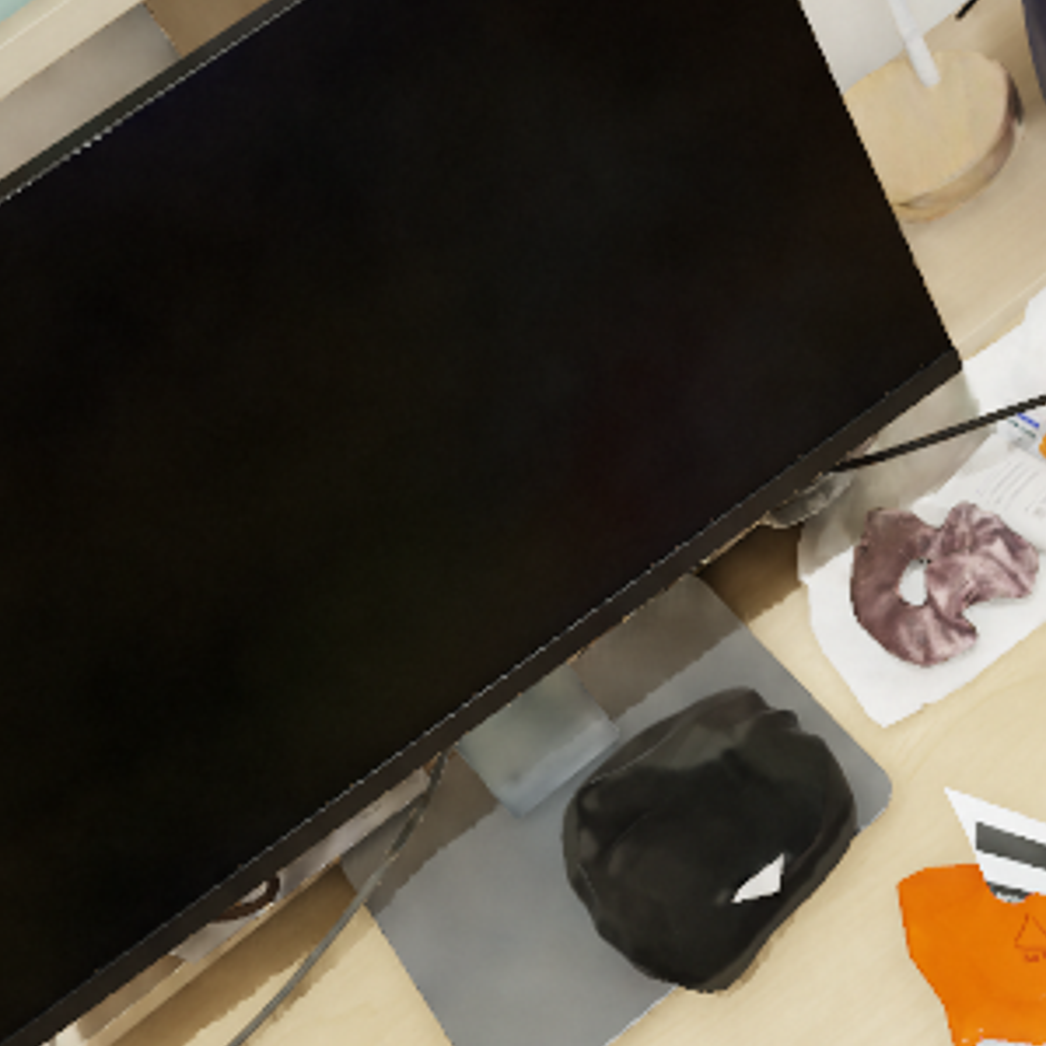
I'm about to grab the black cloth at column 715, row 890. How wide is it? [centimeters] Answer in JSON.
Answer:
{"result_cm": 14.0}
